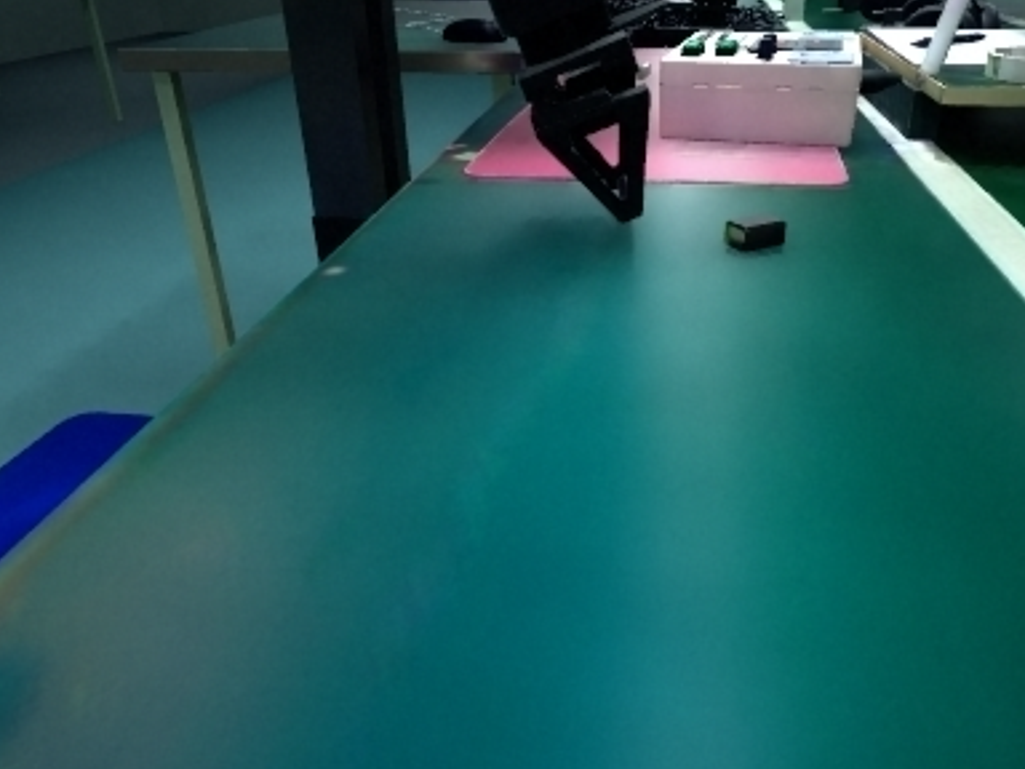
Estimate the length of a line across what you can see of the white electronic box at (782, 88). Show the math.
True size ~ 20.7 cm
Edges: (659, 88), (891, 88)
Size in pixels = 891 - 659 = 232 px
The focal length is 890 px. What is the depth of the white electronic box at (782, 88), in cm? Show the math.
Distance from the camera = focal length * true size / size in pixels = 890 * 20.7 / 232 = 79.4 cm
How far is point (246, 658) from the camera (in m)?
0.252
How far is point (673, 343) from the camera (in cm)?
43.7
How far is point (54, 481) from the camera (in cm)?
80.6
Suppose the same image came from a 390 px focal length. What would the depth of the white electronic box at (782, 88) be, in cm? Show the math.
Distance from the camera = focal length * true size / size in pixels = 390 * 20.7 / 232 = 34.8 cm
